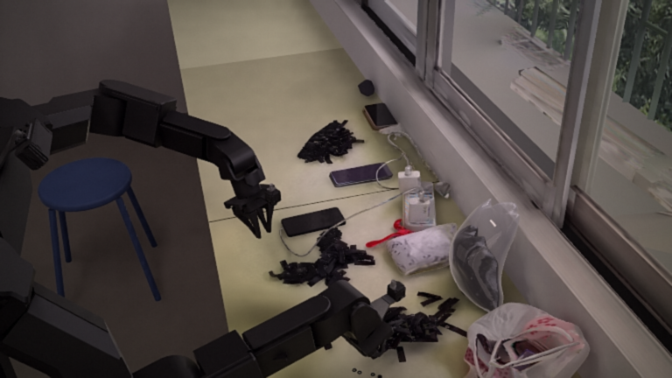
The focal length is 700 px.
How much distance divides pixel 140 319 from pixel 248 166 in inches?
49.70

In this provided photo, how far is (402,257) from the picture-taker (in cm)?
155.7

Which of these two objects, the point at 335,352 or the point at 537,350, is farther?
the point at 335,352

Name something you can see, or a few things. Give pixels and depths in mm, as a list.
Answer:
- black smartphone (302, 222): 1719 mm
- white packet (413, 252): 1558 mm
- red ribbon (403, 232): 1661 mm
- white charger (421, 215): 1657 mm

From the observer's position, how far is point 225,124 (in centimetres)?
217.9

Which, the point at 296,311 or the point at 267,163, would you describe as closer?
the point at 296,311

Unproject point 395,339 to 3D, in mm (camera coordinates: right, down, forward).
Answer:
(115, 290, 1345)

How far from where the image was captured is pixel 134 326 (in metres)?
2.50

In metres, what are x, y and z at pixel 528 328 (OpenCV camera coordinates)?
(0.352, 0.256, 1.284)

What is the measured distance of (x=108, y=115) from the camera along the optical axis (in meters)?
1.52

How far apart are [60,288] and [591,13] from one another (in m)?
2.01

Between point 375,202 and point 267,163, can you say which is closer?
point 375,202

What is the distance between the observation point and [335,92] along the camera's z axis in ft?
7.70

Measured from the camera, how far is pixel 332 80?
2.42 m

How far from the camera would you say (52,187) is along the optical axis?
2429 millimetres

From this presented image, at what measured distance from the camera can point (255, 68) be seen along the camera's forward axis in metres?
2.53

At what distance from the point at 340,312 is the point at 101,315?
1.66 m

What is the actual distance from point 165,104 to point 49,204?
3.468 feet
